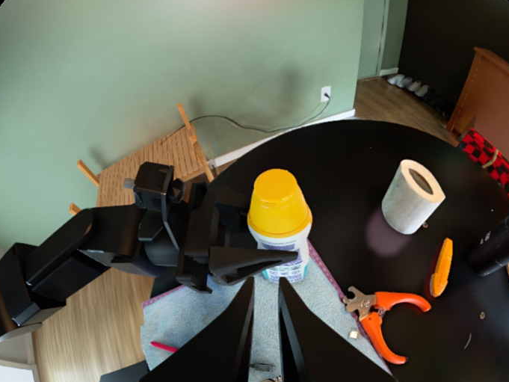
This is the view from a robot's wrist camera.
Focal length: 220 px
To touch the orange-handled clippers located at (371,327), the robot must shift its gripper 14.9 cm to the right, 17.3 cm down and 8.2 cm forward.
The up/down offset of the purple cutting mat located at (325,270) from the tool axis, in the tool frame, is 14.0 cm down.
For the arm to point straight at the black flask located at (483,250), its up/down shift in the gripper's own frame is 8.2 cm down.
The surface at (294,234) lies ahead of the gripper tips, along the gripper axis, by 6.3 cm.
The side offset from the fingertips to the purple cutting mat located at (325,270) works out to 9.3 cm to the right.
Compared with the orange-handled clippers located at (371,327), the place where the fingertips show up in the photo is higher.
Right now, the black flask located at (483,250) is 39.6 cm from the gripper tips.
